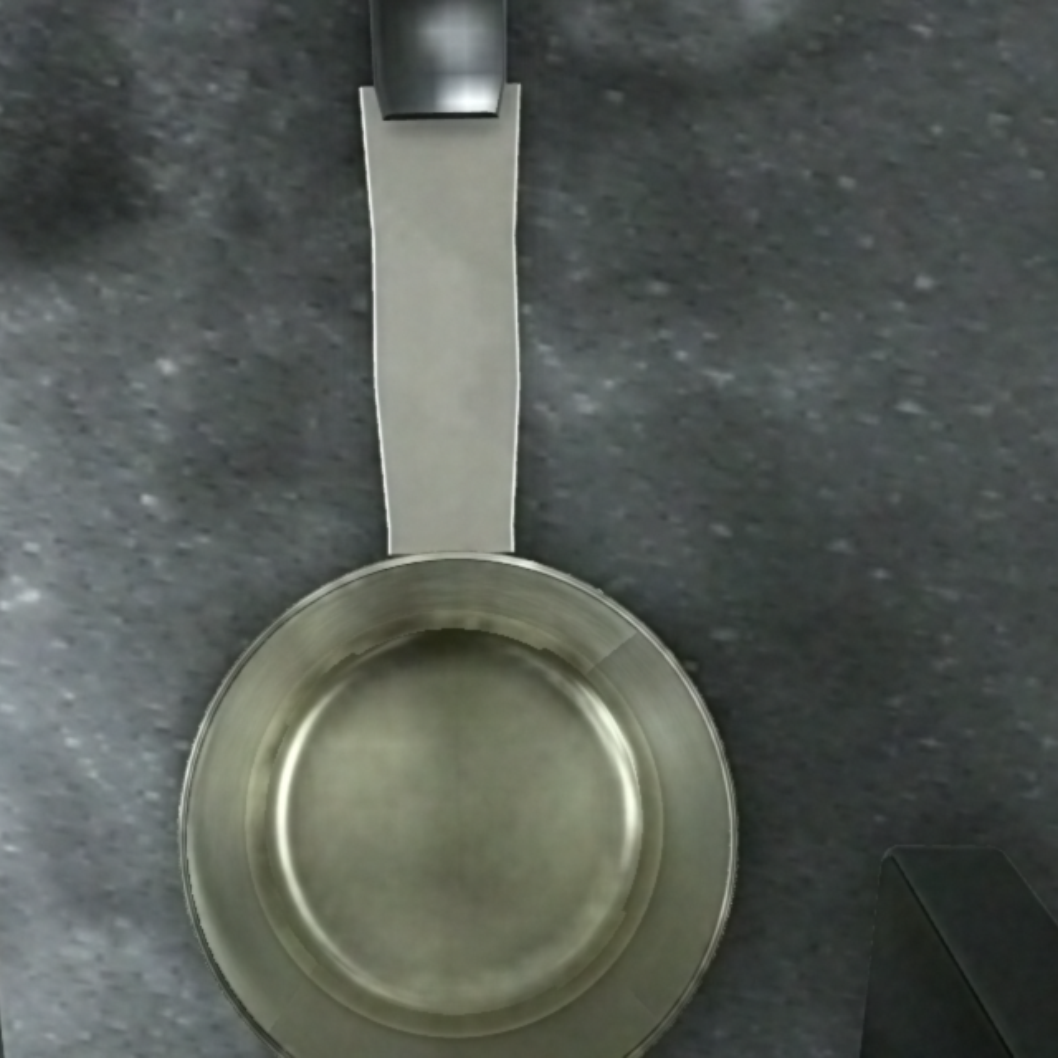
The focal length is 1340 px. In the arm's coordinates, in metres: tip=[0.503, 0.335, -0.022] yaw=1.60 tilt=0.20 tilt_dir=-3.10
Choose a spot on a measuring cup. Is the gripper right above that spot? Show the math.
Measuring cup: pixel (339, 804)
Spot straight below the gripper: (431, 804)
Gap right in the picture: about -0.009 m
Gap up in the picture: about 0.000 m
Picture right, in the arm's axes = (cos(yaw), sin(yaw)) = (cos(1.60), sin(1.60)) = (-0.029, 1.000)
Picture up, in the arm's axes = (-sin(yaw), cos(yaw)) = (-1.000, -0.029)
Move = gap right * picture right + gap up * picture up = -0.009 * (-0.029, 1.000) + 0.000 * (-1.000, -0.029) = (0.000, -0.009) m
Target = tip + move = (0.503, 0.335) + (0.000, -0.009) = (0.503, 0.326) m
Distance to move = sqrt(0.000^2 + (-0.009)^2) = 0.009 m
Lined up (within 0.02 m)? 0.009 < 0.02, so yes
